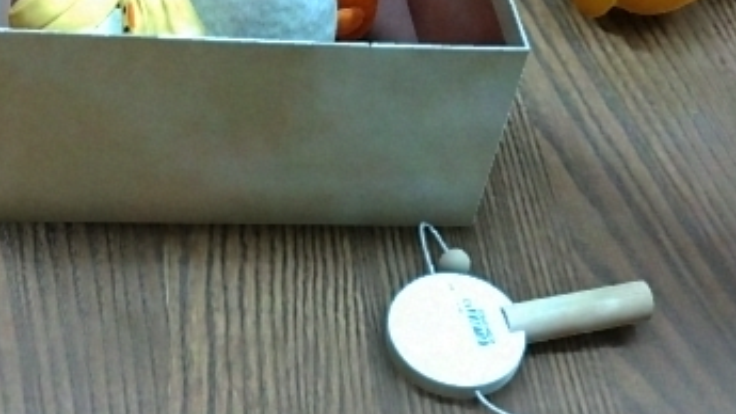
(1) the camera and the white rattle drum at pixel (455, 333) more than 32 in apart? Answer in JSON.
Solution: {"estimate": false}
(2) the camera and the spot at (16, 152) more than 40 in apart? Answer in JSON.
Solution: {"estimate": false}
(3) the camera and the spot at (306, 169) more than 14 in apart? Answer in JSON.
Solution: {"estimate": true}
